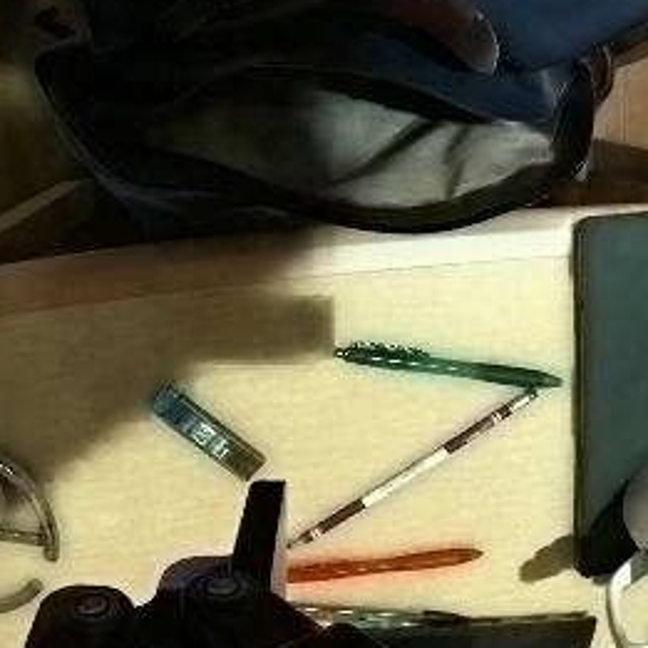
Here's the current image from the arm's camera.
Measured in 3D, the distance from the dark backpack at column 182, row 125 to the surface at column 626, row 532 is 38.8 centimetres.
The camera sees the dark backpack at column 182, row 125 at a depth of 37.2 centimetres.
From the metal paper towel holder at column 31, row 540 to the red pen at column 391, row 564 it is 23.5 centimetres.
